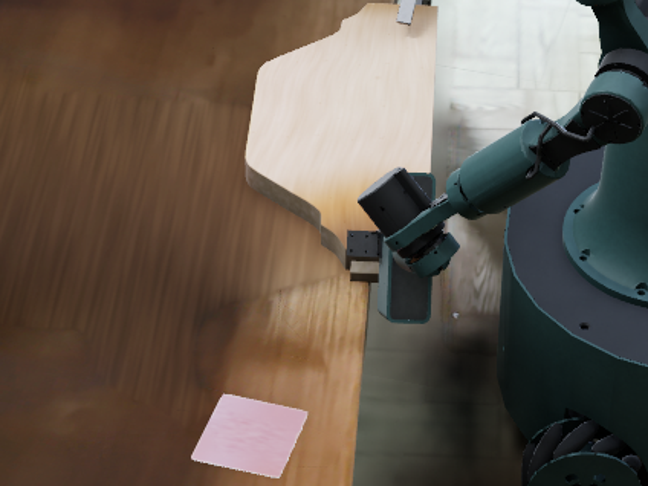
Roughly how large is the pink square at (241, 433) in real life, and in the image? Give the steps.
Physical size ≈ 9.1 cm
Edges: (206, 426), (294, 445)
Apparent size = √((294 − 206)² + (445 − 426)²) = 90 px
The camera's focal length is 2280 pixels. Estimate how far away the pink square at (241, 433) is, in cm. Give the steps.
Distance = focal length × physical size ÷ apparent size = 2280 × 9.1 ÷ 90 = 230.5 cm
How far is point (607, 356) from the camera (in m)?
2.532
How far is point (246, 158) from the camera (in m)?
2.555
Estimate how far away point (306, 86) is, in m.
2.665
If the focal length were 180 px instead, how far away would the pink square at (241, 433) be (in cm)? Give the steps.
Distance = focal length × physical size ÷ apparent size = 180 × 9.1 ÷ 90 = 18.2 cm
